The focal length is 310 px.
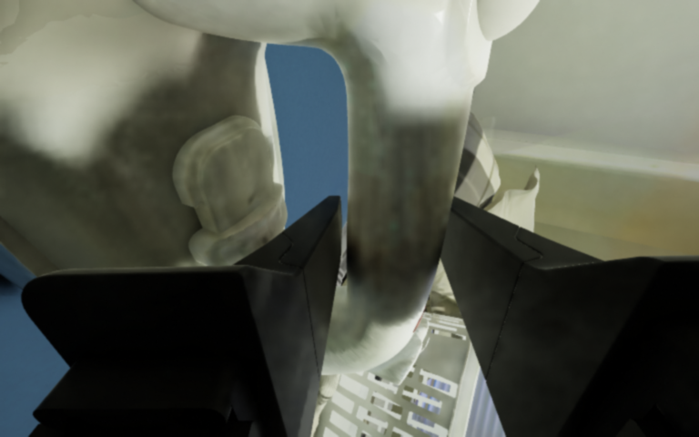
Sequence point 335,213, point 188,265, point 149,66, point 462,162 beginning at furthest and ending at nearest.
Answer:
1. point 462,162
2. point 188,265
3. point 335,213
4. point 149,66

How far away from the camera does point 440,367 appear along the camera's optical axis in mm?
508

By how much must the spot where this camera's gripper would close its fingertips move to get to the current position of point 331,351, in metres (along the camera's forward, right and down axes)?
(0.010, -0.018, 0.055)

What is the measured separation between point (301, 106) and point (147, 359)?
21.5 cm

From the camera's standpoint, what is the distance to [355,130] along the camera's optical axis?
63 mm

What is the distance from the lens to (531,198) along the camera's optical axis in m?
0.851

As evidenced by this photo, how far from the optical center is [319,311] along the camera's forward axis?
0.074 metres

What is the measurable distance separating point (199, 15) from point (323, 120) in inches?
8.51

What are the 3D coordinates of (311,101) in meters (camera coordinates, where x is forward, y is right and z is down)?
(0.241, -0.029, -0.090)

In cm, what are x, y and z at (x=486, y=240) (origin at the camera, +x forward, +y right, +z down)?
(7.1, 3.1, 0.5)

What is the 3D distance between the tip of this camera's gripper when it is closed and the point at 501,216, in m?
0.768

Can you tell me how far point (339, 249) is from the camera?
0.320 feet

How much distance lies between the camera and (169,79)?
0.077 meters

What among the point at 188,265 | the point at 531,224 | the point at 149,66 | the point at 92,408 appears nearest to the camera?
the point at 92,408

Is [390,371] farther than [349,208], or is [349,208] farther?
[390,371]

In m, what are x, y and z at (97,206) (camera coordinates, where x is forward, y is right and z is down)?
(0.085, -0.069, -0.003)

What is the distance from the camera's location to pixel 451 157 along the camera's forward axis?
0.065 m

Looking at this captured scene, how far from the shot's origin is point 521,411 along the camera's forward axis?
0.208 ft

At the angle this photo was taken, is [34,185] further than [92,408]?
Yes

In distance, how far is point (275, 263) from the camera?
2.42 inches

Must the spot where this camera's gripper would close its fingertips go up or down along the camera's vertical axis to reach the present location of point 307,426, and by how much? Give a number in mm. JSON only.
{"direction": "down", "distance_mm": 49}

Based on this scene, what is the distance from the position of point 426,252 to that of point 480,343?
2.7 cm

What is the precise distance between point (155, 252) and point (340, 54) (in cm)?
8.8

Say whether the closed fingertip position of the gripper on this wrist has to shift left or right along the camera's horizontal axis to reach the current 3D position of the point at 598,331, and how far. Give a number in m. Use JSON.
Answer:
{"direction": "right", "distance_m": 0.023}

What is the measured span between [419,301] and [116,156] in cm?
9.1

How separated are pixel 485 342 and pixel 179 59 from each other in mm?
99

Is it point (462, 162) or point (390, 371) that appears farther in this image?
point (462, 162)
